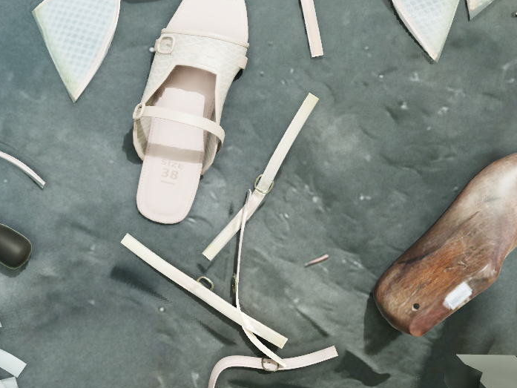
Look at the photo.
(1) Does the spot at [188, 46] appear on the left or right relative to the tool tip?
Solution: left
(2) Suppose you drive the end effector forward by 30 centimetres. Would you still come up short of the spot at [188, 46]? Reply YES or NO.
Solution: YES
